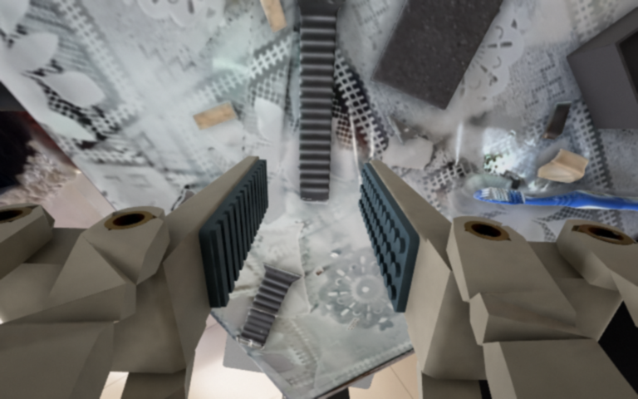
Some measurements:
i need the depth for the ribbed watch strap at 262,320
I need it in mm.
approximately 237 mm
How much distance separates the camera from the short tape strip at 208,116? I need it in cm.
approximately 19.4 cm
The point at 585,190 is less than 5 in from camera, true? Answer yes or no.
no
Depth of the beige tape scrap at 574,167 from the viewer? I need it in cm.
approximately 19.7 cm
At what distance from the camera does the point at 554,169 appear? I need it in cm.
approximately 20.3 cm
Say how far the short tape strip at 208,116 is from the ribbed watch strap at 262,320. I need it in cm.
approximately 17.5 cm
